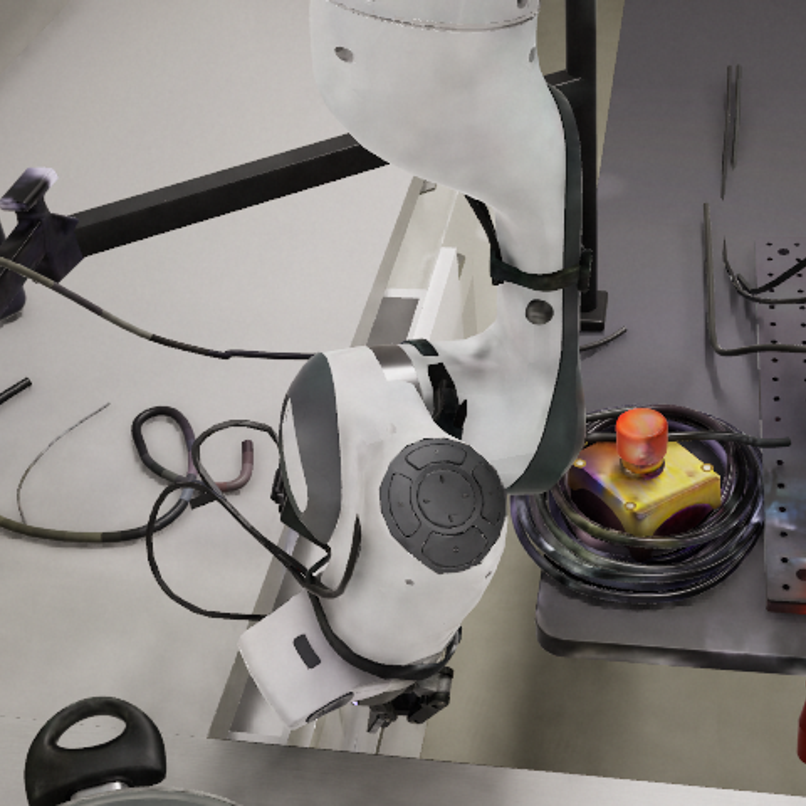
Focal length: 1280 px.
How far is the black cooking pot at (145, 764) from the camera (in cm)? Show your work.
Physical size ≈ 7.9 cm
Opposite edges: (25, 761), (160, 733)
Size in the image = √((160 − 25)² + (761 − 733)²) = 138 px
Depth = focal length × physical size ÷ size in the image = 1280 × 7.9 ÷ 138 = 73.3 cm
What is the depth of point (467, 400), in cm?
73.3
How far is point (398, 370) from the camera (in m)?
0.731
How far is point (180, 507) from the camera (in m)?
1.049
